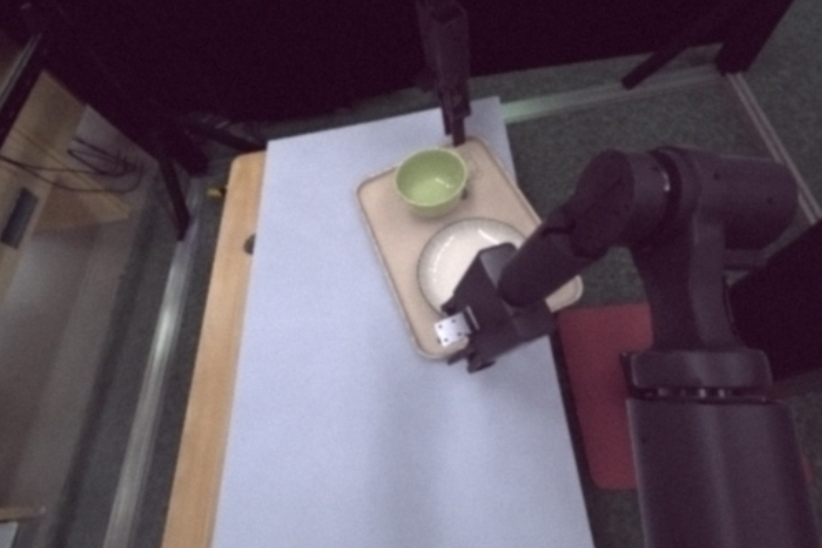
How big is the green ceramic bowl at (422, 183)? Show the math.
Actual span ~ 12.6 cm
Edge pixels: (406, 205), (457, 154)
Apparent span = sqrt((457 - 406)**2 + (205 - 154)**2) = 72 px
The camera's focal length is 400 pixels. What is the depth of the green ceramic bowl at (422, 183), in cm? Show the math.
Depth = focal length * actual span / apparent span = 400 * 12.6 / 72 = 70.0 cm
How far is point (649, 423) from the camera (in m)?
0.210
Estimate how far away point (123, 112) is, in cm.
150.4
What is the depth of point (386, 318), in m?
0.648
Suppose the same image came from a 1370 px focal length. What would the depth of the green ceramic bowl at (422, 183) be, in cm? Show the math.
Depth = focal length * actual span / apparent span = 1370 * 12.6 / 72 = 239.8 cm
